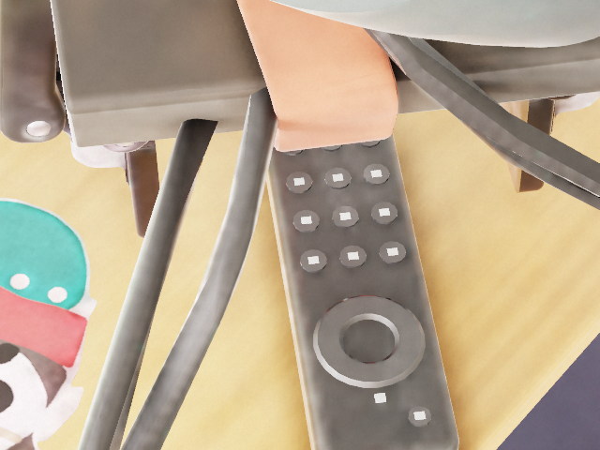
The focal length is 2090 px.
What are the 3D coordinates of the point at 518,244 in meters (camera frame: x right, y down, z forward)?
(0.054, 0.005, 0.517)

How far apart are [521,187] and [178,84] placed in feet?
0.66

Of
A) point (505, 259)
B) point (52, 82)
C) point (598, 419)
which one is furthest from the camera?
point (598, 419)

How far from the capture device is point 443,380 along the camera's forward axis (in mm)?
476

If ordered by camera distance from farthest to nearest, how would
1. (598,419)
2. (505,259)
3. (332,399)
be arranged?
1. (598,419)
2. (505,259)
3. (332,399)

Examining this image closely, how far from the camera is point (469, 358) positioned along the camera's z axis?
19.59 inches

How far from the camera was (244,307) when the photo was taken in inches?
19.93

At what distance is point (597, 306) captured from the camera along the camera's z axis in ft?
1.66

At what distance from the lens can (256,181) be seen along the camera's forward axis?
12.24 inches

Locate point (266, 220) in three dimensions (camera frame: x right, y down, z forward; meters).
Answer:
(-0.008, -0.001, 0.522)

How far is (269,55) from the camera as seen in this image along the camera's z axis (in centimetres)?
31.0

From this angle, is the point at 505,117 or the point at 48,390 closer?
the point at 505,117

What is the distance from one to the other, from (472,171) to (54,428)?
0.13 metres

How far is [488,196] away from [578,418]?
56.8 centimetres

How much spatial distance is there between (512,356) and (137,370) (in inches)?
7.87

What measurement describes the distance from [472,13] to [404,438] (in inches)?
10.49

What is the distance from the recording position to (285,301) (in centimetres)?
50.7

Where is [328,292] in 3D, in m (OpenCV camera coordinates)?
(0.007, 0.016, 0.490)

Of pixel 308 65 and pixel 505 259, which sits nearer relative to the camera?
pixel 308 65

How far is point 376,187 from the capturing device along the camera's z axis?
0.51 metres

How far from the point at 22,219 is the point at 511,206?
0.12 metres

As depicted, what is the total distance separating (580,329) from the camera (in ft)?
1.65

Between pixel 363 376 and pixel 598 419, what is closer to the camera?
pixel 363 376
